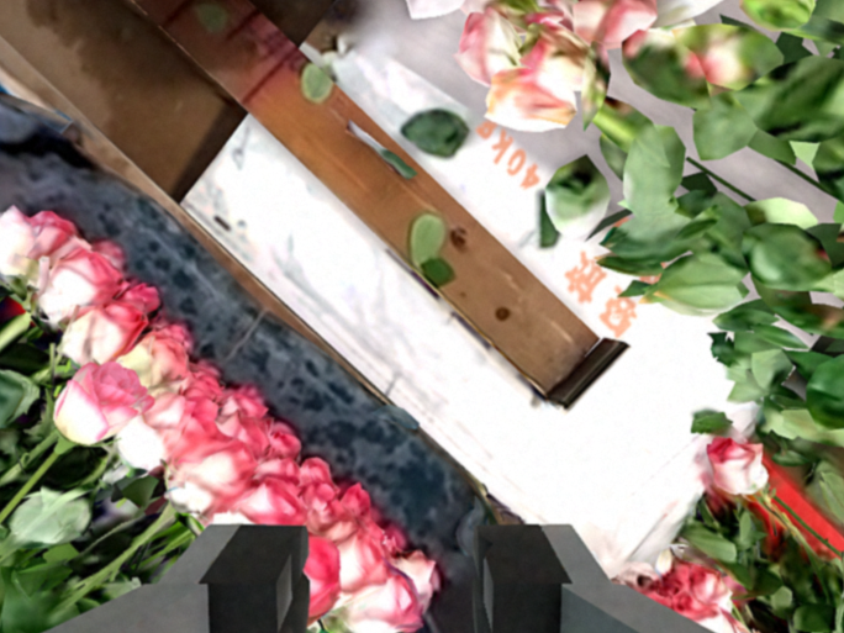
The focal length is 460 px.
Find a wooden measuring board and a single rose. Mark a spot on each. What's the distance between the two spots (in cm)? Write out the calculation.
Wooden measuring board: pixel (259, 61), depth ≈ 43.1 cm
Single rose: pixel (723, 452), depth ≈ 44.7 cm
Offset in the image plane ≈ 57.5 cm
Depth offset = 44.7 - 43.1 = 1.6 cm
Total distance = sqrt(offset in the image plane^2 + depth offset^2) = sqrt(57.5^2 + 1.6^2) = 57.5 cm
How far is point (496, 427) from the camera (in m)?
0.464
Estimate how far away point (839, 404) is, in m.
0.414
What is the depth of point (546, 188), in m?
0.439
